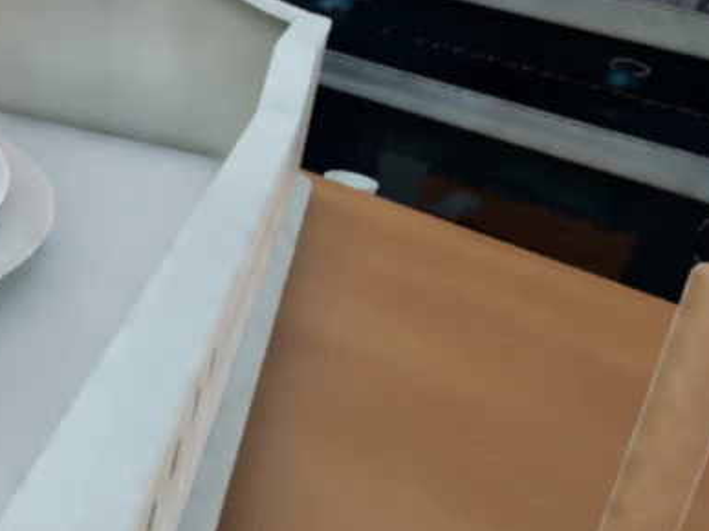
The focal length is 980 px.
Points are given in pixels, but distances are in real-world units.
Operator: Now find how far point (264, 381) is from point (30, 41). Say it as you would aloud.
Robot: twenty-two centimetres
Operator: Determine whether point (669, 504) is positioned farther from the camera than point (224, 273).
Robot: nope
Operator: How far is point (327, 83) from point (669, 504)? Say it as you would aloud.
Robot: one hundred twenty-seven centimetres
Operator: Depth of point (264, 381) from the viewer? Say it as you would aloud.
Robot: twenty-five centimetres
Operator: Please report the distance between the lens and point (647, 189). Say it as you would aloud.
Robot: one hundred twenty-three centimetres
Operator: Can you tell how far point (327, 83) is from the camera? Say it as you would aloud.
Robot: one hundred thirty-seven centimetres
